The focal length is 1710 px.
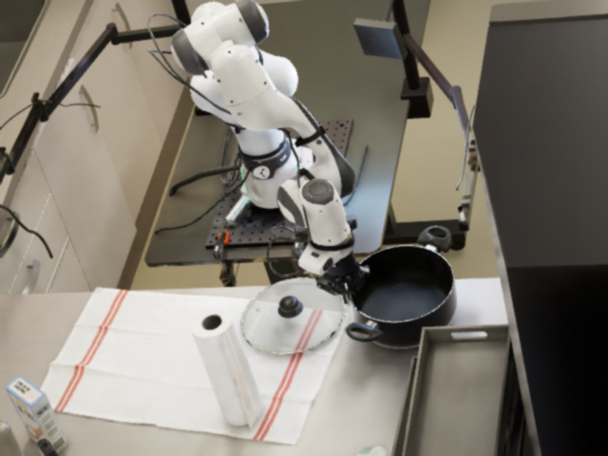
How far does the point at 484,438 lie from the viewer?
350.9 centimetres

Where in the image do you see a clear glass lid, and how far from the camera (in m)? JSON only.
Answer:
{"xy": [297, 308], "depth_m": 3.960}

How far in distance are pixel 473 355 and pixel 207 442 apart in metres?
0.62

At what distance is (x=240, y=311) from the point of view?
4.05 meters

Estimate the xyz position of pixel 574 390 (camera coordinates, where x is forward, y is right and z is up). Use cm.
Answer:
(301.6, 47.7, -28.7)

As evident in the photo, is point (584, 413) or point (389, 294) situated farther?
point (389, 294)

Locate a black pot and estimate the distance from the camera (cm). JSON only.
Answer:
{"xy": [400, 309], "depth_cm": 393.3}

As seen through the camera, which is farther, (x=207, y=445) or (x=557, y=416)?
(x=207, y=445)

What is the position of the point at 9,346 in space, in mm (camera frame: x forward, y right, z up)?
(4129, -712, -285)

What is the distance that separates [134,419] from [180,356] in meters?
0.20

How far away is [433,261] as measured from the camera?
154.94 inches

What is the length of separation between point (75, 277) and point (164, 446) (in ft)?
4.51

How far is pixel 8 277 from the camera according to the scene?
4616 millimetres

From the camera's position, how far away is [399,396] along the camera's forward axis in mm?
3744

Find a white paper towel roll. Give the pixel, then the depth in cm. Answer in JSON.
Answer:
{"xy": [207, 325], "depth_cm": 365.0}

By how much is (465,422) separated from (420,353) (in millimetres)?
194

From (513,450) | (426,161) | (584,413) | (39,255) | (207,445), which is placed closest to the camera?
(584,413)

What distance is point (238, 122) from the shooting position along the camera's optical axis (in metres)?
3.67

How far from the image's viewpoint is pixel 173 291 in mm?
4153

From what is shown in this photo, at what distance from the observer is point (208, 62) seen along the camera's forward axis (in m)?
3.66
